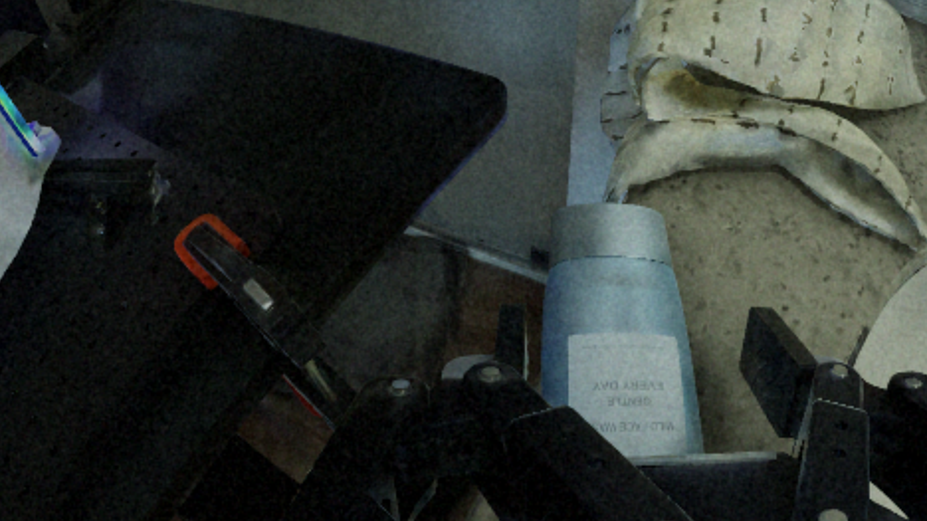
Tell me whether the patterned cloth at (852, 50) is above or below the gripper axis in the wrist view, and how far. I need it in centimetres. Roughly is fine. Say it as you would aloud.
nine centimetres up
Break down the path from the hand to the point at (246, 452) into its three gripper-frame parts. I need it in centimetres. Roughly is fine. Say it as you would aloud.
twenty-four centimetres left, seventeen centimetres down and fifteen centimetres forward
does the gripper need to shift left to line up with the patterned cloth
no
What advance is still needed to bring the fingertips level with the patterned cloth? I need it in centimetres. Roughly is fine. Say it as you would aloud.
twelve centimetres
